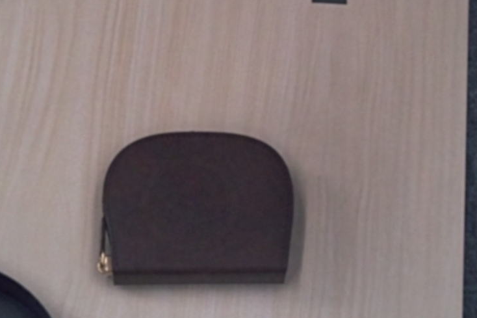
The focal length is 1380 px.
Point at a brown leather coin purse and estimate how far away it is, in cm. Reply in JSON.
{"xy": [190, 235], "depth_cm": 77.2}
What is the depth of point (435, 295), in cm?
78.5
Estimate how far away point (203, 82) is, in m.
0.85
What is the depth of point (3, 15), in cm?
87.8
